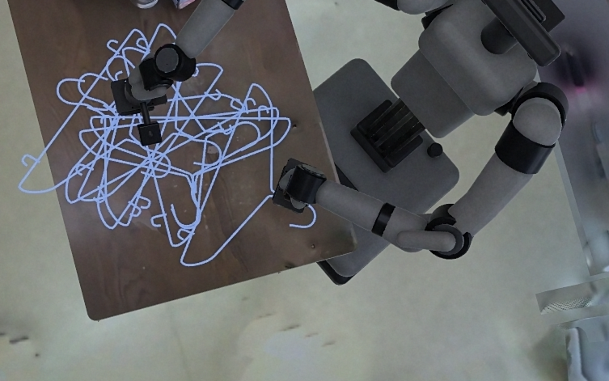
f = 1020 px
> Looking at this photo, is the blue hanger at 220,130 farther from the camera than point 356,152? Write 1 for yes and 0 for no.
0
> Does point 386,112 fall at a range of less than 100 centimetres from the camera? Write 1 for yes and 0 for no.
0
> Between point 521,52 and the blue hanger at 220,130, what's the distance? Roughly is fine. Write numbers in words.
sixty-seven centimetres
